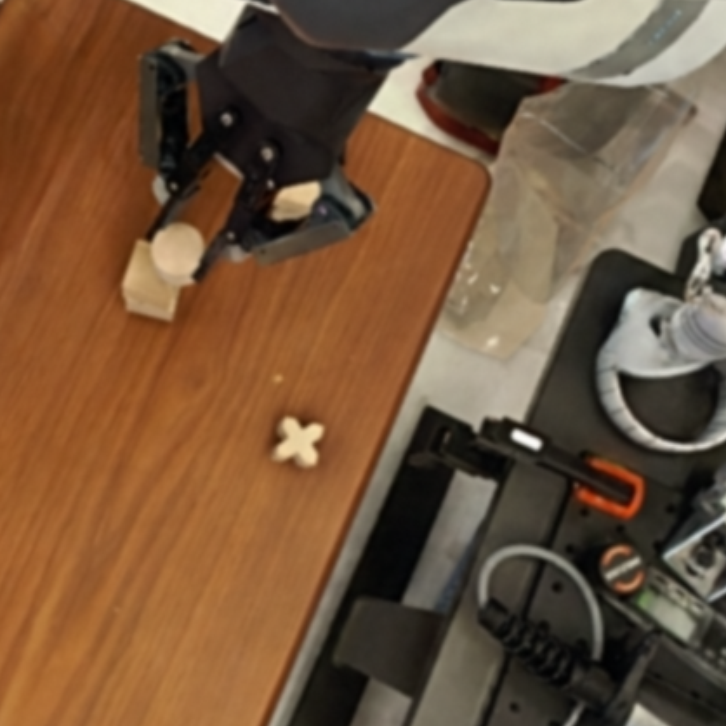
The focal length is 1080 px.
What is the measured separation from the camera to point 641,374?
0.704 meters

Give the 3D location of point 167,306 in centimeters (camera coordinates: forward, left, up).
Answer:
(62.0, 11.5, 3.3)

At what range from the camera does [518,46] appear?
0.322 metres

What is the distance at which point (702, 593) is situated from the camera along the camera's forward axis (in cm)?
71.1

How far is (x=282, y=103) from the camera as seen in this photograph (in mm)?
467

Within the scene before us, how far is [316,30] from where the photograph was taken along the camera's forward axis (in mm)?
301

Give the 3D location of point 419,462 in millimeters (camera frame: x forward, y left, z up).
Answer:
(889, -42, -79)

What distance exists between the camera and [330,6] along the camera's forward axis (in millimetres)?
287

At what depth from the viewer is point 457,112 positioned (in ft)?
4.834

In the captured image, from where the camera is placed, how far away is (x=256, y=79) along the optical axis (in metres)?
0.465

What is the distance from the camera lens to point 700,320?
643 mm
